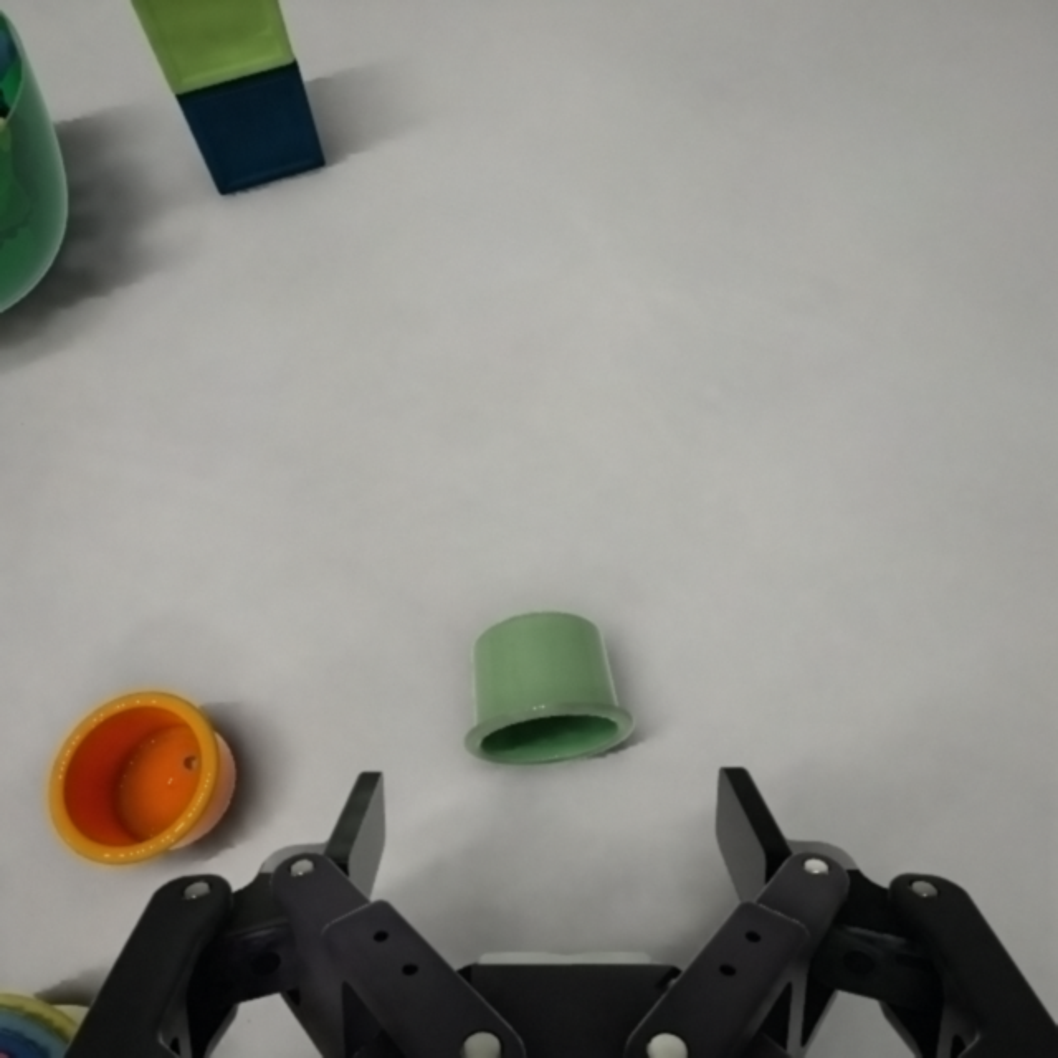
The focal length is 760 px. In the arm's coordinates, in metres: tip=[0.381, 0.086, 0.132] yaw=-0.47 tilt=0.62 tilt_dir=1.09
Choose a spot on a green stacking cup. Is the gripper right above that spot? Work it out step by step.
Green stacking cup: pixel (564, 690)
Where the gripper would land: (544, 799)
Error right in the image ~ 0.004 m
Error up in the image ~ 0.027 m
Image right, in the arm's axes = (cos(yaw), sin(yaw)) = (cos(-0.47), sin(-0.47)) = (0.892, -0.453)
Image up, in the arm's axes = (-sin(yaw), cos(yaw)) = (0.453, 0.892)
Move = error right * image right + error up * image up = 0.004 * (0.892, -0.453) + 0.027 * (0.453, 0.892) = (0.016, 0.022) m
New position = tip + move = (0.381, 0.086) + (0.016, 0.022) = (0.397, 0.108) m
Distance to move = sqrt(0.016**2 + 0.022**2) = 0.027 m
Lined up (within 0.02 m)? 0.027 >= 0.02, so no
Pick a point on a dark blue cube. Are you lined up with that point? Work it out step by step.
Dark blue cube: pixel (225, 126)
Where the gripper would land: (544, 799)
Error right in the image ~ -0.144 m
Error up in the image ~ 0.287 m
Image right, in the arm's axes = (cos(yaw), sin(yaw)) = (cos(-0.47), sin(-0.47)) = (0.892, -0.453)
Image up, in the arm's axes = (-sin(yaw), cos(yaw)) = (0.453, 0.892)
Move = error right * image right + error up * image up = -0.144 * (0.892, -0.453) + 0.287 * (0.453, 0.892) = (0.002, 0.321) m
New position = tip + move = (0.381, 0.086) + (0.002, 0.321) = (0.383, 0.407) m
Distance to move = sqrt(0.002**2 + 0.321**2) = 0.321 m
Lined up (within 0.02 m)? 0.321 >= 0.02, so no
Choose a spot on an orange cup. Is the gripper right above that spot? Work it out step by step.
Orange cup: pixel (111, 794)
Where the gripper would land: (544, 799)
Error right in the image ~ -0.146 m
Error up in the image ~ 0.001 m
Image right, in the arm's axes = (cos(yaw), sin(yaw)) = (cos(-0.47), sin(-0.47)) = (0.892, -0.453)
Image up, in the arm's axes = (-sin(yaw), cos(yaw)) = (0.453, 0.892)
Move = error right * image right + error up * image up = -0.146 * (0.892, -0.453) + 0.001 * (0.453, 0.892) = (-0.130, 0.067) m
New position = tip + move = (0.381, 0.086) + (-0.130, 0.067) = (0.251, 0.153) m
Distance to move = sqrt((-0.130)**2 + 0.067**2) = 0.146 m
Lined up (within 0.02 m)? 0.146 >= 0.02, so no
